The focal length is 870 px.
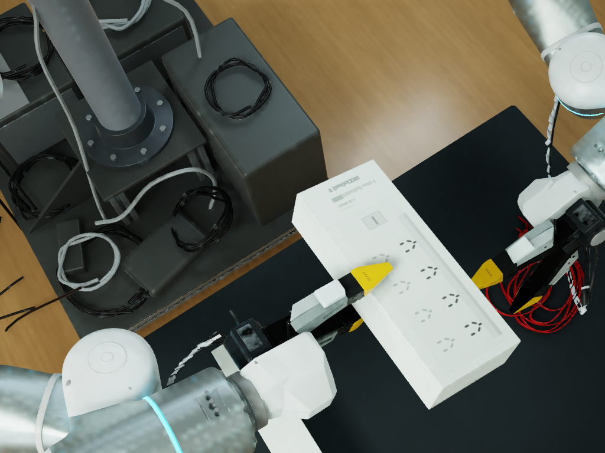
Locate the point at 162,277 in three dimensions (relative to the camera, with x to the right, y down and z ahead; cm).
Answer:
(-33.3, 12.2, 207.5)

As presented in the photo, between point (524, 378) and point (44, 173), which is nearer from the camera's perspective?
point (524, 378)

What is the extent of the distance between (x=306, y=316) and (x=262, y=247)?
123.2cm

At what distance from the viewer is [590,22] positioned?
1212 mm

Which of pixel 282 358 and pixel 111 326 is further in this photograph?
pixel 111 326

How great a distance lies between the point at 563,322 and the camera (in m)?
1.374

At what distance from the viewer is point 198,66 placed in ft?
6.680

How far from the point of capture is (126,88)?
192.7cm

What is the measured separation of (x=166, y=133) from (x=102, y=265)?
37.1 cm

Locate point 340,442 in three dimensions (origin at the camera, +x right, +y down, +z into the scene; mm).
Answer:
(58, 331, 1332)

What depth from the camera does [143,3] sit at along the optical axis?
219.1 cm

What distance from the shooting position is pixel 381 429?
1.334m

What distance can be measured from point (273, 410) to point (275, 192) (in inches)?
46.69

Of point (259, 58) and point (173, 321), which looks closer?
point (173, 321)

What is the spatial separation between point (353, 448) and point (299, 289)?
276mm

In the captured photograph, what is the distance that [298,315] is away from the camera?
903mm

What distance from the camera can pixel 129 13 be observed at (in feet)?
7.268
